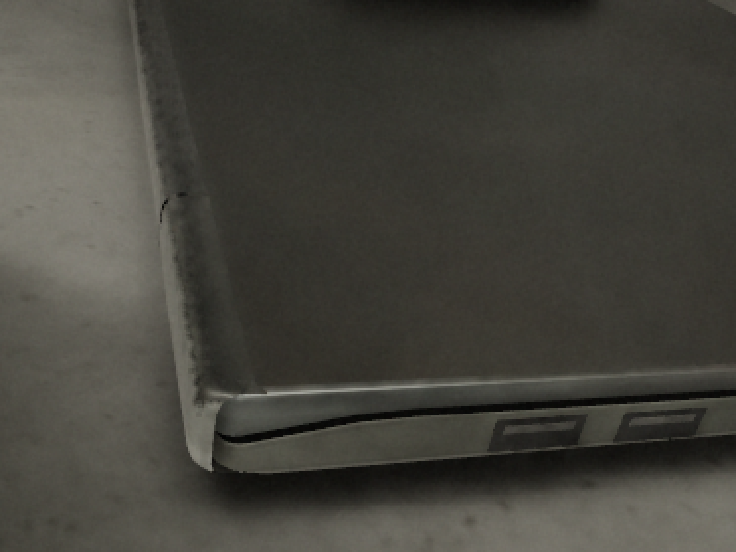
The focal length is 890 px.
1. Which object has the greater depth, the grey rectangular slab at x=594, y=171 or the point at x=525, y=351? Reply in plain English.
The grey rectangular slab at x=594, y=171 is further.
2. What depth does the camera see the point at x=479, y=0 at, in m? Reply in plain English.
It's about 0.293 meters away.
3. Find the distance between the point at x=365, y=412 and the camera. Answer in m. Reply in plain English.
0.111 meters or so.
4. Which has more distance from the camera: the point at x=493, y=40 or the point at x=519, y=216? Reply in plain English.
That would be the point at x=493, y=40.
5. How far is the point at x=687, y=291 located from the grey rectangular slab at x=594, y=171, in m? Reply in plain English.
That's roughly 0.045 meters.
